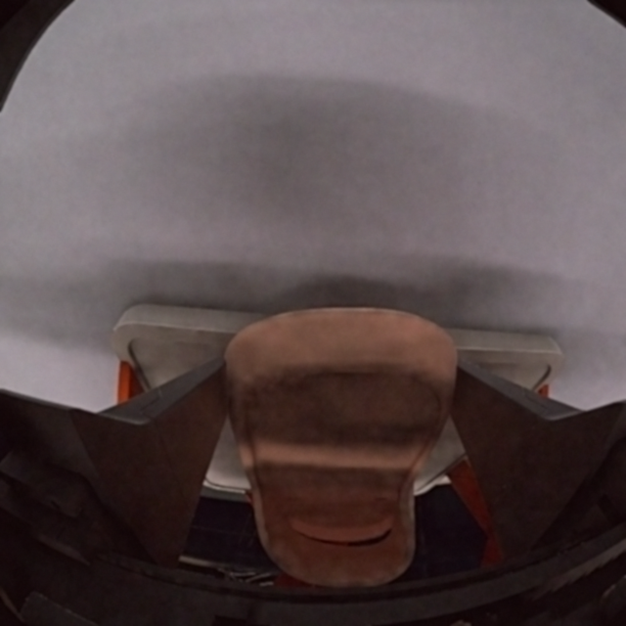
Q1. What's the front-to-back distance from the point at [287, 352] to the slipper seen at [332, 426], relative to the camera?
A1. 26 mm

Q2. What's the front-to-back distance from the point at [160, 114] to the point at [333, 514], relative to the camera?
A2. 149 mm

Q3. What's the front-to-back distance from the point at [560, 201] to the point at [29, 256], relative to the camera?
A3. 20 mm

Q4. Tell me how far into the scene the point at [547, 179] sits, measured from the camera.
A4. 85 mm

